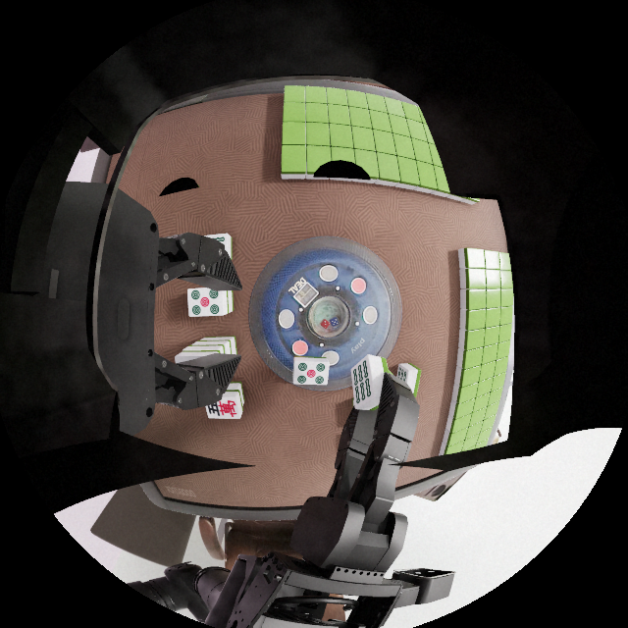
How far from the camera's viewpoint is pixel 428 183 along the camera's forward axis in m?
0.30

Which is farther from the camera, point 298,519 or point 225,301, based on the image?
point 225,301

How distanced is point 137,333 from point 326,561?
0.522 ft

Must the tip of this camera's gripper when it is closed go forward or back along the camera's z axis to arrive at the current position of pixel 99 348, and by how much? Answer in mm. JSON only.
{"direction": "back", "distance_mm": 159}

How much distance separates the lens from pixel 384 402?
185 millimetres

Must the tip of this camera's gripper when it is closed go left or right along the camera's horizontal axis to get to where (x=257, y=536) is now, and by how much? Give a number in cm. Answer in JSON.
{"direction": "left", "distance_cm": 17.1}

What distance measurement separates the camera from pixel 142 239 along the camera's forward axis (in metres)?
0.06

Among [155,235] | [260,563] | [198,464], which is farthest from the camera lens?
[260,563]

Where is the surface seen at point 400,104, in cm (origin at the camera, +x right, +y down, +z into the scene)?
(16.4, -39.5, 27.4)

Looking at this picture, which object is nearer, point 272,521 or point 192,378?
point 192,378

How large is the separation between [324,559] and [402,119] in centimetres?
56.0

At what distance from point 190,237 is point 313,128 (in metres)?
0.30

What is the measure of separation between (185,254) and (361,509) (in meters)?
0.19

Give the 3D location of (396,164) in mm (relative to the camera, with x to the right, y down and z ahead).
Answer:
(132, -238, 289)

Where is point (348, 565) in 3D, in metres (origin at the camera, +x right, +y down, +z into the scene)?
(0.022, 0.160, 0.078)

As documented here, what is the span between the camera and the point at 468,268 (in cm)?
33.5

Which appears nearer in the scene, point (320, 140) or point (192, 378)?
point (192, 378)

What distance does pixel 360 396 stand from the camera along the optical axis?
217mm

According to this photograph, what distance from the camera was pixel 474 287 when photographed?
0.33 meters

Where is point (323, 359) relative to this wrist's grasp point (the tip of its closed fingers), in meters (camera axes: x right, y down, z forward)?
(0.092, 0.058, 0.119)

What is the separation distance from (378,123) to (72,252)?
427 mm

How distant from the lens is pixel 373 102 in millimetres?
270

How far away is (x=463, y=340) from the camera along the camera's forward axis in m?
0.35

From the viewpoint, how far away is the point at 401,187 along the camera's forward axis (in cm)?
31.8

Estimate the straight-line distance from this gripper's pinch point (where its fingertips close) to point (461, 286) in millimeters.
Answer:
377

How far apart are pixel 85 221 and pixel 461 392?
0.50m

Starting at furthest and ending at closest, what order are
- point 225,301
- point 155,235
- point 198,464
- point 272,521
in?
point 272,521 → point 225,301 → point 155,235 → point 198,464
